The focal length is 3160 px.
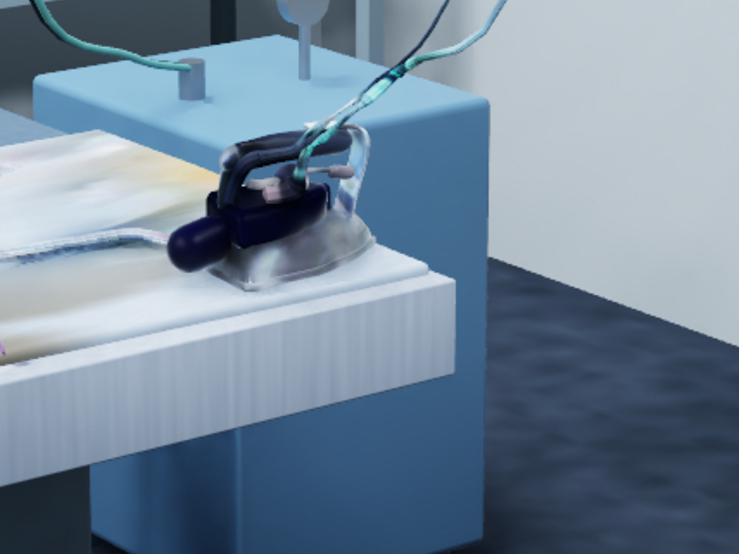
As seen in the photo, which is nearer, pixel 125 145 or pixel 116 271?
pixel 116 271

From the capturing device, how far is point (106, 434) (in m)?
2.89

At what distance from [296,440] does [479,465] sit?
32.8 cm

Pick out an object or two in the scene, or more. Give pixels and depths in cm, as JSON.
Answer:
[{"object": "steam iron", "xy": [299, 249], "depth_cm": 306.3}, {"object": "green steam hose", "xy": [301, 180], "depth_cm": 302.9}, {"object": "light grey cord", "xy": [92, 237], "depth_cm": 316.5}]

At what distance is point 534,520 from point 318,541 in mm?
507

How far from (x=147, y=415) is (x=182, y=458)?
125.2 cm

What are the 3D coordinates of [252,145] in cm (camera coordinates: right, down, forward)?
(-11.2, -12.7, 304.6)

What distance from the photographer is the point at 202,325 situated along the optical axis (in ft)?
9.74

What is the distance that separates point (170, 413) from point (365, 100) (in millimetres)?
345

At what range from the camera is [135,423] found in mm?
2909

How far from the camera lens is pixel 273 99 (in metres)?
4.16

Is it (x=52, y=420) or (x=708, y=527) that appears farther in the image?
(x=708, y=527)

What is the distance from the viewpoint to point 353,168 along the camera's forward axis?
3105mm

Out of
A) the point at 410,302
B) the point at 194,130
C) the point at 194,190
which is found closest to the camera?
the point at 410,302

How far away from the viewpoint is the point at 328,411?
13.557ft

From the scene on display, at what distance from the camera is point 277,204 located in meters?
3.04

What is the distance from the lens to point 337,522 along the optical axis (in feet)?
13.74

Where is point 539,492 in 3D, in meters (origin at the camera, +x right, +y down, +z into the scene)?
(0.252, 0.319, 4.686)
